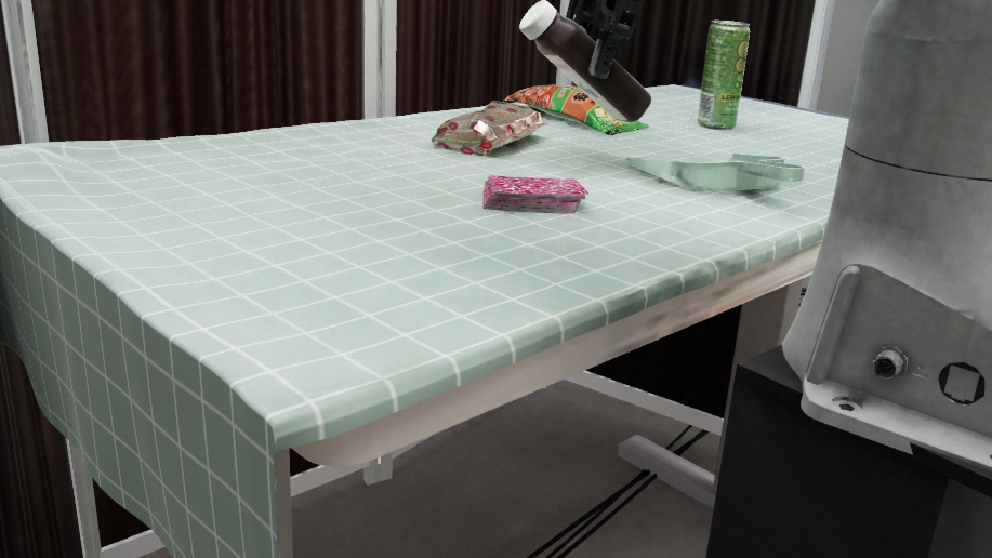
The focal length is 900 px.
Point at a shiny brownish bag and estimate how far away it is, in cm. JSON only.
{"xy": [508, 117], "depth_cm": 109.7}
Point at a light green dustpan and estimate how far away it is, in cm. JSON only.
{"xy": [746, 169], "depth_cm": 93.9}
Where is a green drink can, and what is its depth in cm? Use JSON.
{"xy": [726, 94], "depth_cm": 126.6}
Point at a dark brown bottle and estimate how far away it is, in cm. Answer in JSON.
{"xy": [625, 105], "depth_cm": 98.1}
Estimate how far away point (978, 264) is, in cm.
46.8
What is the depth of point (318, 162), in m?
0.95
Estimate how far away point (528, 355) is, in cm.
58.8
